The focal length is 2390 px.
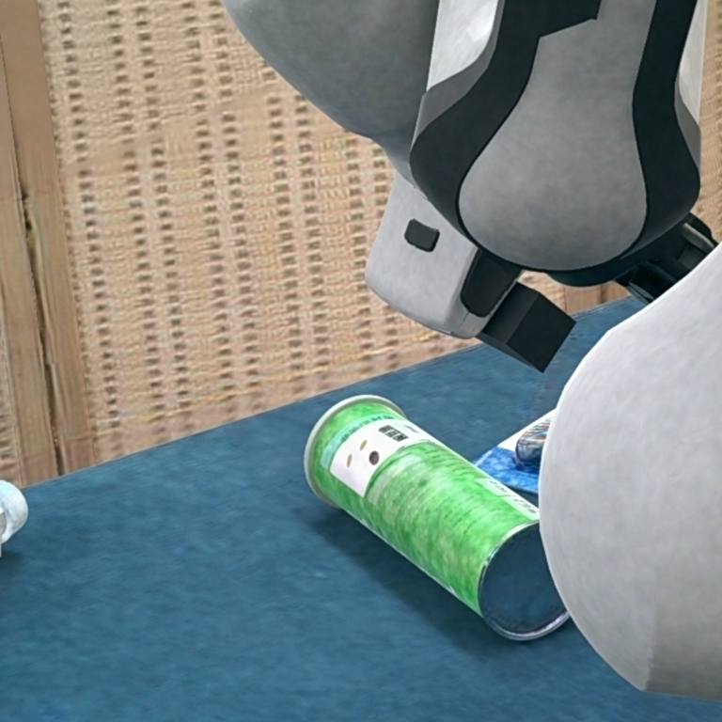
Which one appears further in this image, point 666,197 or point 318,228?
point 318,228

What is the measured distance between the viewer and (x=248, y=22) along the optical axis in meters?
0.89

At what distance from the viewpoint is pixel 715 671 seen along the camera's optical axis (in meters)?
0.58

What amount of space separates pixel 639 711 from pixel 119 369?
0.96m

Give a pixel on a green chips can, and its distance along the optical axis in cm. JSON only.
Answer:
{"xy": [368, 447], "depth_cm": 135.4}

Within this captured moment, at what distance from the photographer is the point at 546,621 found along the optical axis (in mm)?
1262

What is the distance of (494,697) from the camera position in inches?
47.58

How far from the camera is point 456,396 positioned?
61.70 inches

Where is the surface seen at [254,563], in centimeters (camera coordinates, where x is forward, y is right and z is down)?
(136.1, -6.1, 11.5)

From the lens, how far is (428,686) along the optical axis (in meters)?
1.22

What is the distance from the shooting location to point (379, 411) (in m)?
1.39

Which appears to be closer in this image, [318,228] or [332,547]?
[332,547]

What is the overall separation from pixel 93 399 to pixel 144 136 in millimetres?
238

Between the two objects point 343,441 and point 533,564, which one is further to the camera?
point 343,441

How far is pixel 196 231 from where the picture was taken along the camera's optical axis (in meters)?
2.03

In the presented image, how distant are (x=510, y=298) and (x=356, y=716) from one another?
0.32 metres

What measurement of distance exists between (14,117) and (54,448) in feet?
0.98

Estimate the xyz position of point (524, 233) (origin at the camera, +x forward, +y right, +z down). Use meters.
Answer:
(0.813, 0.056, -0.043)
